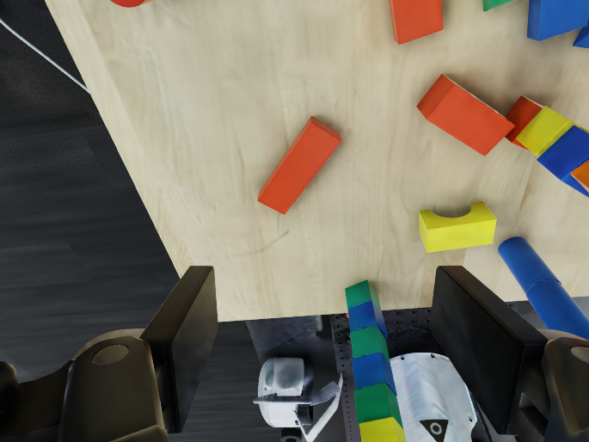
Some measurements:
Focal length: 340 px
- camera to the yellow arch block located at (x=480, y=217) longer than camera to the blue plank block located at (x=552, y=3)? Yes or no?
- yes
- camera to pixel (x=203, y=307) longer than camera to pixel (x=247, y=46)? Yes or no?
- no
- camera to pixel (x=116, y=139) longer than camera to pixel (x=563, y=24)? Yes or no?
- yes
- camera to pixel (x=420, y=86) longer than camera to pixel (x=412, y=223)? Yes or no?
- no
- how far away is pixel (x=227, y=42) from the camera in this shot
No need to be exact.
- I'd say 25 centimetres.
